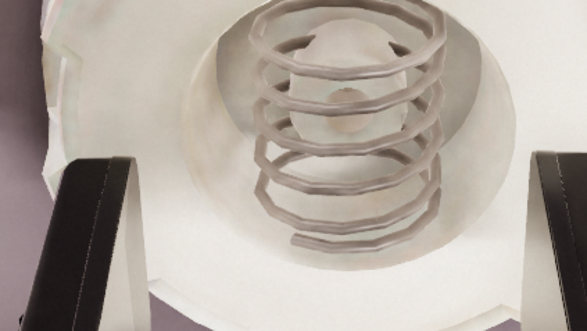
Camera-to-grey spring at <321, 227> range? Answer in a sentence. From where the picture was taken, the grey spring at <321, 227> is about 15.3 cm away.
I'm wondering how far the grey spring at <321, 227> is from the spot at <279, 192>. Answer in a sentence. The vector from the spot at <279, 192> to the grey spring at <321, 227> has a length of 1.6 cm.
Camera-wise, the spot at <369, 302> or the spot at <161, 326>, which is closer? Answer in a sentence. Between the spot at <369, 302> and the spot at <161, 326>, the lens is nearest to the spot at <369, 302>.
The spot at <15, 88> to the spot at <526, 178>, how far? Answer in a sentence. The spot at <15, 88> and the spot at <526, 178> are 5.7 cm apart.
